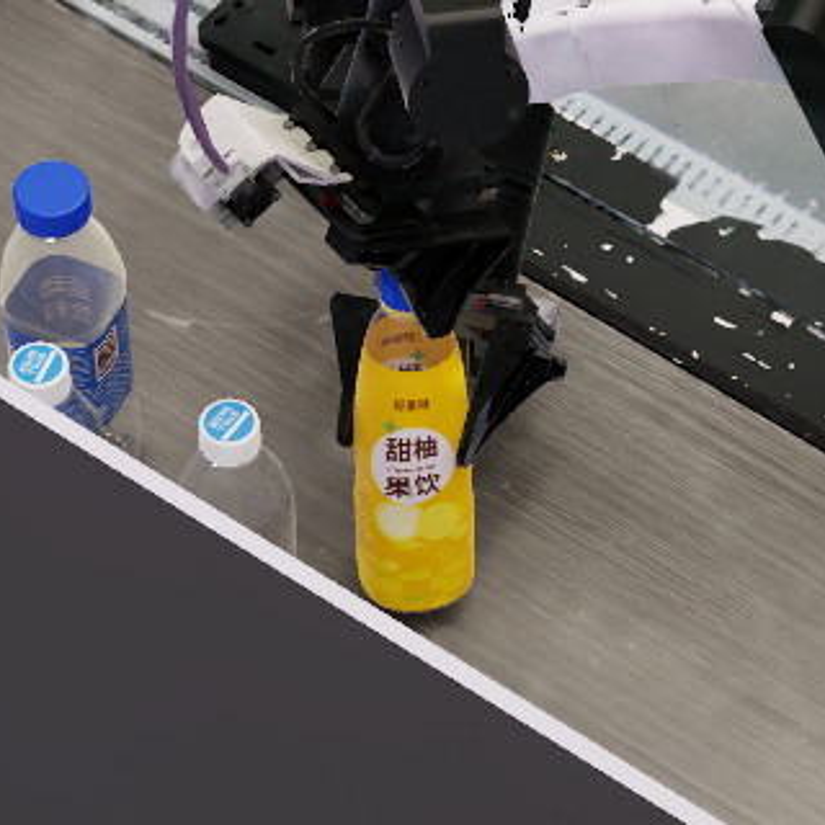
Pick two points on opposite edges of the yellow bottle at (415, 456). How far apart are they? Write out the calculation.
Actual span ≈ 5.4 cm
Edges: (355, 456), (456, 456)
Apparent span = 456 − 355 = 101 px
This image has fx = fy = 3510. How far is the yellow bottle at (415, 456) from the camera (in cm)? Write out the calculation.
Depth = focal length × actual span / apparent span = 3510 × 5.4 / 101 = 187.7 cm
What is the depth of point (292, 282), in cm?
205.6
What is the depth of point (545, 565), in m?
1.940
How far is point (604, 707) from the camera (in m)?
1.886
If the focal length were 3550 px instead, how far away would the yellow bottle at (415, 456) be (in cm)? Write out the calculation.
Depth = focal length × actual span / apparent span = 3550 × 5.4 / 101 = 189.8 cm
